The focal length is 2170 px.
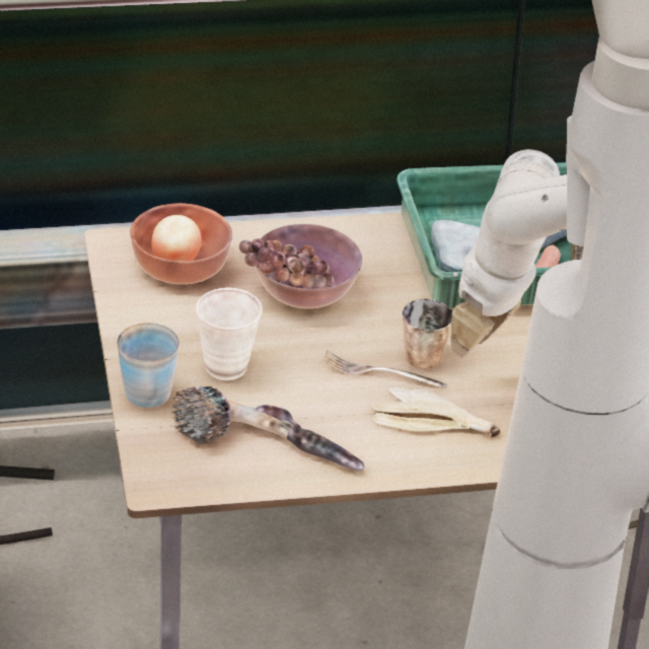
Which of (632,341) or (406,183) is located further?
(406,183)

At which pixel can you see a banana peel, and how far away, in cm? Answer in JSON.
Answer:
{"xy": [439, 406], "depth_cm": 290.9}

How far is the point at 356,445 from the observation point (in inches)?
113.03

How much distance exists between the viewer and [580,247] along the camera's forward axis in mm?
3177

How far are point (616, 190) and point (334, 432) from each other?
0.843 metres

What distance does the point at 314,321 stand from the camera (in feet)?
10.064

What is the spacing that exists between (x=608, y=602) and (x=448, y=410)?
48.5cm

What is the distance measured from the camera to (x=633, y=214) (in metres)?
2.154

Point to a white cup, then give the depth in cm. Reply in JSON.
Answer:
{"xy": [238, 309], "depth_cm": 295.7}

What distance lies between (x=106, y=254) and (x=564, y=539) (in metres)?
1.016

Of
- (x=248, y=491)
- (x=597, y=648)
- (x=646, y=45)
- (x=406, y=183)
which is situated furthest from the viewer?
(x=406, y=183)

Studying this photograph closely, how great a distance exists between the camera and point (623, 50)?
6.858 feet

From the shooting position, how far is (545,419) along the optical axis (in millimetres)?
2325

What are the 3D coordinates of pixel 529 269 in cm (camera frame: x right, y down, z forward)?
(26.5, -7.1, 279.8)

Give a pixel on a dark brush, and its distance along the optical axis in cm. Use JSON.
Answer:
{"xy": [215, 423], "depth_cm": 282.9}

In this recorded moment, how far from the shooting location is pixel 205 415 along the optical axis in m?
2.841

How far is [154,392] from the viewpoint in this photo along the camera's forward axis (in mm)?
2880

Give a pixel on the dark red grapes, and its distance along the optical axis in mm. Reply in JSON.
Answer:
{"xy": [256, 256], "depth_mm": 3028}

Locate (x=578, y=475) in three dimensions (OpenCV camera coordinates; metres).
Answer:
(0.275, 0.163, 2.348)

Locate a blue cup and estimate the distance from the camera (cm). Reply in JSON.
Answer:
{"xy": [140, 367], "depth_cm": 284.4}

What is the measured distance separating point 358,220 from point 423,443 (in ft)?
1.639

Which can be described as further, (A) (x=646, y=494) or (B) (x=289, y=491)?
(B) (x=289, y=491)
